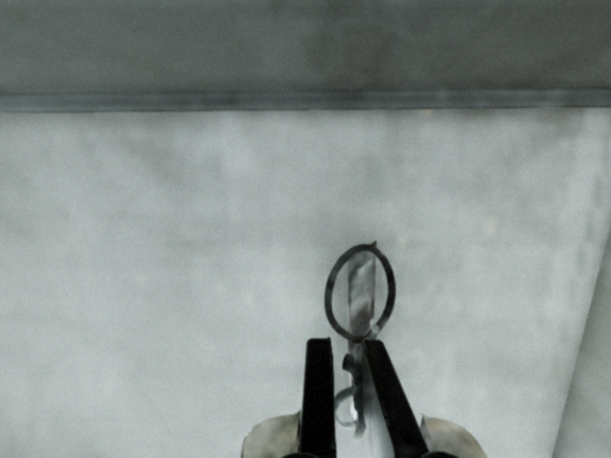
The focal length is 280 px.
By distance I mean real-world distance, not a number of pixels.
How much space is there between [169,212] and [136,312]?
0.162ft

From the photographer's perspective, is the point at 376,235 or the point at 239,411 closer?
the point at 376,235

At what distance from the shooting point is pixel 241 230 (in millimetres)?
117

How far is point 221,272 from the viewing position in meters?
0.122

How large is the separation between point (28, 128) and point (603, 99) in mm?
211

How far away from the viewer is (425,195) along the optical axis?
111 mm

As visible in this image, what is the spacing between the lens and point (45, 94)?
0.103 m

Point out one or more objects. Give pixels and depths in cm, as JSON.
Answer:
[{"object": "silver barrette", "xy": [359, 302], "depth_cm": 8.9}]

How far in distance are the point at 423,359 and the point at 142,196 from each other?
14.2 centimetres

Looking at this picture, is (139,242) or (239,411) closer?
(139,242)

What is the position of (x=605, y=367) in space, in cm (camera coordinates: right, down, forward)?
(12.5, 5.8, 11.4)

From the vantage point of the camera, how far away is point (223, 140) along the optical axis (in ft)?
0.357

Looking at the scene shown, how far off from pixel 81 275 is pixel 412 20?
0.151 meters

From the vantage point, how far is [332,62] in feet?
0.267

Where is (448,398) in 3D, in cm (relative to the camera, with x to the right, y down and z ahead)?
(6.9, 8.2, 13.5)

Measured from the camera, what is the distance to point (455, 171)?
108 millimetres

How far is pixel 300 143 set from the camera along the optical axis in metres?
0.108

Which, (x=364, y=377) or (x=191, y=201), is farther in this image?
(x=191, y=201)
